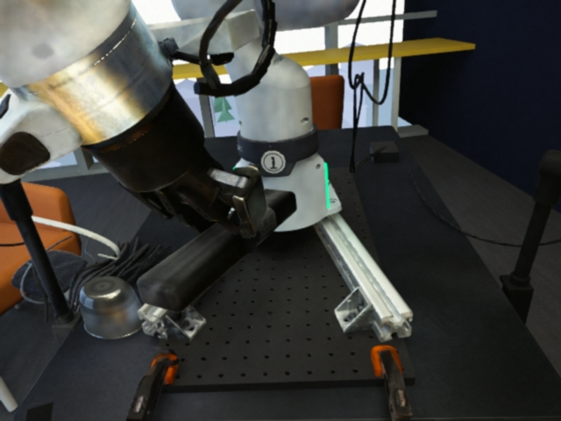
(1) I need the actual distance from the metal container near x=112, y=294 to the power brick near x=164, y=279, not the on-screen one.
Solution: about 26.4 cm
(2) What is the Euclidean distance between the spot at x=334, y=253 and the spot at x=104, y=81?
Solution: about 48.2 cm
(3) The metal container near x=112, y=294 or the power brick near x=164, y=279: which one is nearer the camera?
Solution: the power brick
